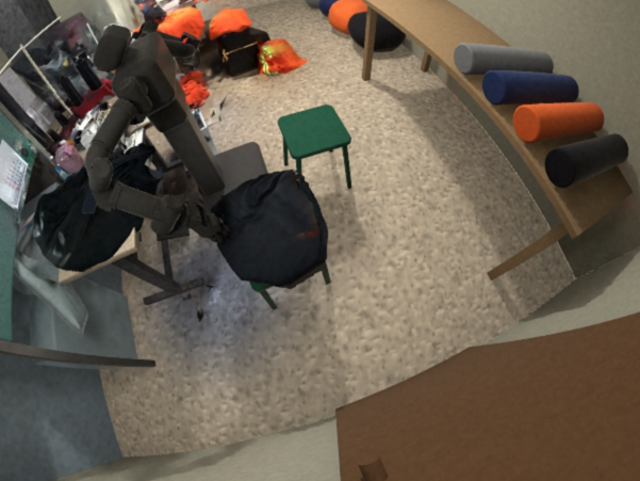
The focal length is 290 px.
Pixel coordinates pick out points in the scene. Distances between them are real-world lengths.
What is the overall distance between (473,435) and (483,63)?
59.24 inches

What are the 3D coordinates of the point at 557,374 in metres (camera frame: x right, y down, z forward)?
(0.565, 0.320, 0.466)

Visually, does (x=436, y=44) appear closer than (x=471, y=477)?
No

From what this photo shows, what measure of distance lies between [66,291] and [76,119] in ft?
3.135

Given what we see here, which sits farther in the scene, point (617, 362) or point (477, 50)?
point (477, 50)

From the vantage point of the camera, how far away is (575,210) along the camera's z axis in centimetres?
86.9

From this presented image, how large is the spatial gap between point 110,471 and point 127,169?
1531mm

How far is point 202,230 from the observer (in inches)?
36.40

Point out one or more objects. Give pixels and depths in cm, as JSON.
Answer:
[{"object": "dark fabric", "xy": [325, 234], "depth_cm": 116.9}, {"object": "red cloth", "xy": [91, 96], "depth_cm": 111.6}, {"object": "thread cone", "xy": [68, 90], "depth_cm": 98.2}]

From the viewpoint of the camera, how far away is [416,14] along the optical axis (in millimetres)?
1484

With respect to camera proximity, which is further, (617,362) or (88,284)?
(88,284)

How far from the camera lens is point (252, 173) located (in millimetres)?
1660

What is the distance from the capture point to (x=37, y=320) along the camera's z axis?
87.5cm

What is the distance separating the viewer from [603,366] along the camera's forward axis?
1.127 feet

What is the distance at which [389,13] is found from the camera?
1.476m

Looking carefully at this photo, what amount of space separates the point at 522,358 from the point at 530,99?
3.859 feet

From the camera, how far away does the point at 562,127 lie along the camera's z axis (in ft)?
2.915

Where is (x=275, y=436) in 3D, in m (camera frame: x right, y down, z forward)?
(-0.236, 1.015, 1.239)
